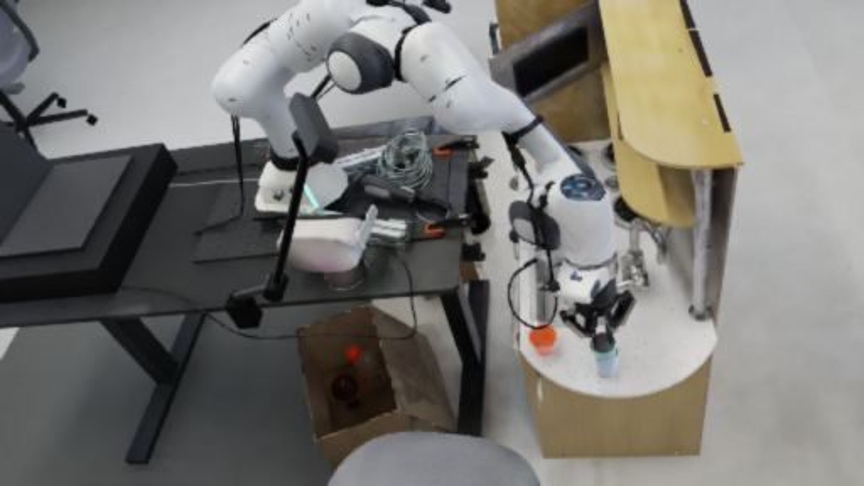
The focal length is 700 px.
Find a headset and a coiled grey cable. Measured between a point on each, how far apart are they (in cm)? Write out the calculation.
Headset: pixel (348, 240), depth ≈ 135.4 cm
Coiled grey cable: pixel (422, 145), depth ≈ 165.4 cm
Difference in the image plane ≈ 26.5 cm
Depth difference = 165.4 - 135.4 = 30.0 cm
Distance = sqrt(difference in the image plane^2 + depth difference^2) = sqrt(26.5^2 + 30.0^2) = 40.0 cm
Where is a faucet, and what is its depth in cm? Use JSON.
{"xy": [635, 232], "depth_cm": 139.9}
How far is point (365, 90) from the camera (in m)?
1.14
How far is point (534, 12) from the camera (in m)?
1.60
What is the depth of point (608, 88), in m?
1.58
